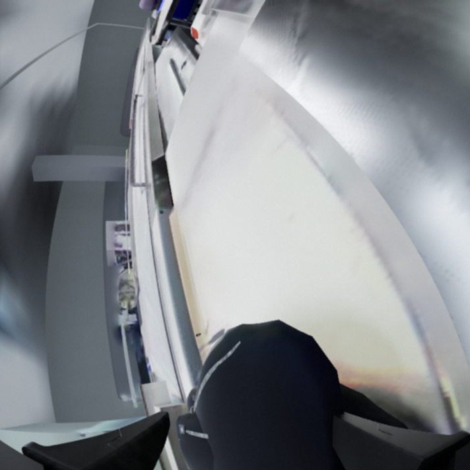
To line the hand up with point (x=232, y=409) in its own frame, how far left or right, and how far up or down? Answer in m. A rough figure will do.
left by 0.01 m and down by 0.03 m
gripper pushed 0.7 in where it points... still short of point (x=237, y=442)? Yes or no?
yes
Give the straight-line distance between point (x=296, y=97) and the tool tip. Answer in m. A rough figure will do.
0.23 m
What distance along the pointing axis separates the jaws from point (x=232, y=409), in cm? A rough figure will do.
5 cm
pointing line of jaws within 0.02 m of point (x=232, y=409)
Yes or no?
no
